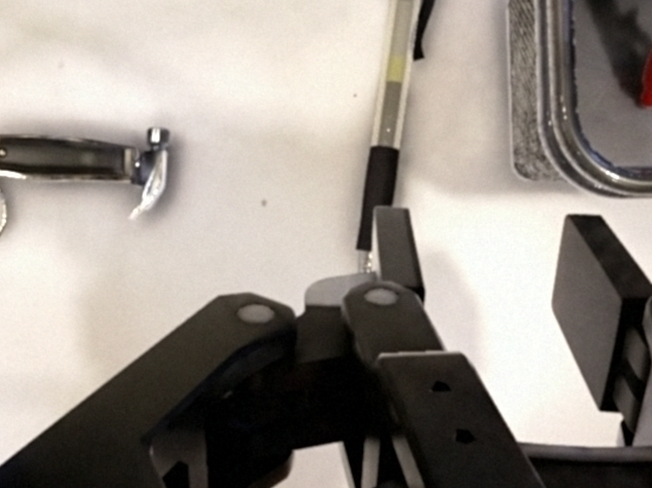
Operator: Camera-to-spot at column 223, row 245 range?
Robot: 0.309 m
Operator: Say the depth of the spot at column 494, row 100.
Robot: 0.309 m
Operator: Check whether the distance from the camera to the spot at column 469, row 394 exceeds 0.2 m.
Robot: No
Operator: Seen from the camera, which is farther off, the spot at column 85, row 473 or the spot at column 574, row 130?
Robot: The spot at column 574, row 130
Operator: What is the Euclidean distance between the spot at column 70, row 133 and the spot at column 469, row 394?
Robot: 0.253 m
